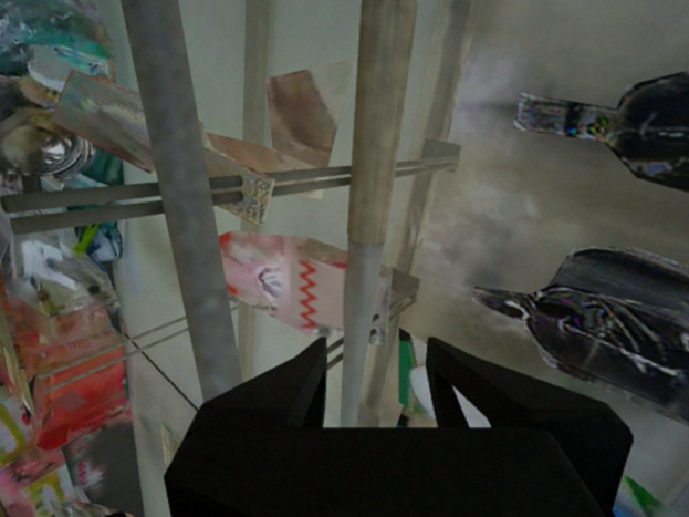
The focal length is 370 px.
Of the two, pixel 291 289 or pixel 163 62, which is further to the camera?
pixel 291 289

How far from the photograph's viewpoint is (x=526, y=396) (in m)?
0.079

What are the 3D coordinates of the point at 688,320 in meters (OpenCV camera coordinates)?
(0.165, 0.030, 0.175)

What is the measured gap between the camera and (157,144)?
10.0 cm

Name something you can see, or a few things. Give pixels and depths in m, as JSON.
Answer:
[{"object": "reddish-brown flat panel", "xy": [300, 121], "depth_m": 0.249}, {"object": "long-handled utensil", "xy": [376, 122], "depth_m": 0.167}, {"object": "grey ladle", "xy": [152, 27], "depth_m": 0.086}]

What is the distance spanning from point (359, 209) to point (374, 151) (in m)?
0.033

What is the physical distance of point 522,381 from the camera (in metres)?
0.090

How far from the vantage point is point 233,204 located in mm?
153

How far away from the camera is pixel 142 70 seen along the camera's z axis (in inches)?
3.57

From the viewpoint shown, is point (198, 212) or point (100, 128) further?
point (100, 128)

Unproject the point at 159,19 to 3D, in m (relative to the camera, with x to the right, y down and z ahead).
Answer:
(-0.043, -0.055, 0.086)

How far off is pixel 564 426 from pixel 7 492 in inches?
56.55

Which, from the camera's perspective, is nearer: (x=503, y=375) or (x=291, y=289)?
(x=503, y=375)

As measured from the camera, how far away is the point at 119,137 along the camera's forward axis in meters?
0.205

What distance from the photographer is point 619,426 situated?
2.76 inches

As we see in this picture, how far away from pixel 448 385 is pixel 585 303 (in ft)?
0.418

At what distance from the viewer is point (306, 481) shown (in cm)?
6.2

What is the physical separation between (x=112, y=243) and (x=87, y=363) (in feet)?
1.255
